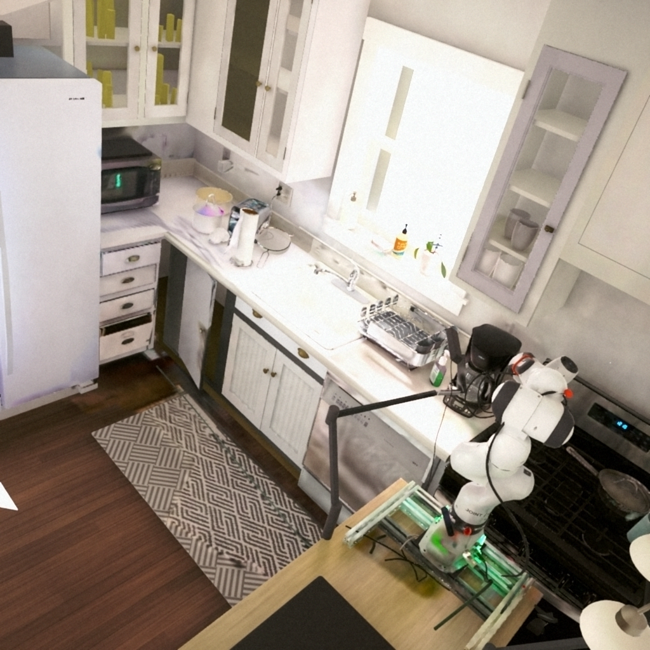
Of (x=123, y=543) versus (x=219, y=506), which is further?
(x=219, y=506)

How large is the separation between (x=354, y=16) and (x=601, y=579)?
248.9cm

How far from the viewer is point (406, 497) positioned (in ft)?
7.164

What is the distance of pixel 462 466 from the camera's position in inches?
73.60

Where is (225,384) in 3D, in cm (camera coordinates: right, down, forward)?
(-56.7, 34.2, 353.3)

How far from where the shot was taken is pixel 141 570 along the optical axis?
2.710m

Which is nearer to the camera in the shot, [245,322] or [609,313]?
[609,313]

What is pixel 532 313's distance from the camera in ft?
7.653

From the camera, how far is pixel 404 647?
5.794ft

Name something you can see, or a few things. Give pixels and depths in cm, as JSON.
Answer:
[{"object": "paper towel roll", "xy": [244, 237], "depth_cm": 316.2}, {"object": "glass cabinet door", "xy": [528, 204], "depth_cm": 223.0}]

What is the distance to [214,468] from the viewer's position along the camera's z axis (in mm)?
3257

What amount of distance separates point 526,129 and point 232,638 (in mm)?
1868

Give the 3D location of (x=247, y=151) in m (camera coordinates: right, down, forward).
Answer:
(-0.403, -0.901, 3.213)

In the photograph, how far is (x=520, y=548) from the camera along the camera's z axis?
2188 mm

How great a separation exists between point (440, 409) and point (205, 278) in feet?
4.670

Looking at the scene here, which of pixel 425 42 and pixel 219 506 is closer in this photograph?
pixel 425 42

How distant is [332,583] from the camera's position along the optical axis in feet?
6.189

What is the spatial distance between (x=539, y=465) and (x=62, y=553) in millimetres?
2059
